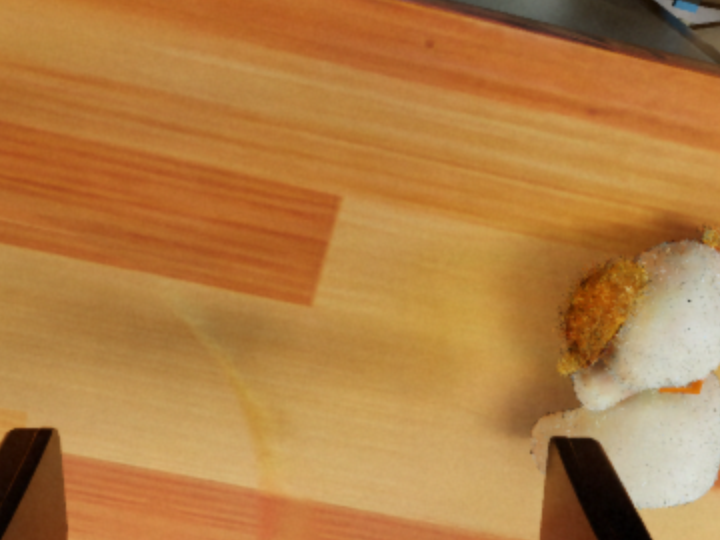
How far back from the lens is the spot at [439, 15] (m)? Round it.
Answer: Close to 0.21 m.
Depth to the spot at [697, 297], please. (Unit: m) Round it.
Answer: I'd estimate 0.20 m.
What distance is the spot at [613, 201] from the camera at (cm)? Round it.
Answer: The depth is 23 cm.
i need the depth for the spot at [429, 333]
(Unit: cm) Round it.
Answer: 24 cm.
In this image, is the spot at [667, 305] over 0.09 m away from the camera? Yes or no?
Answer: yes
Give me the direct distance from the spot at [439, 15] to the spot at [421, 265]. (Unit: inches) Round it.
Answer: Looks like 2 in.
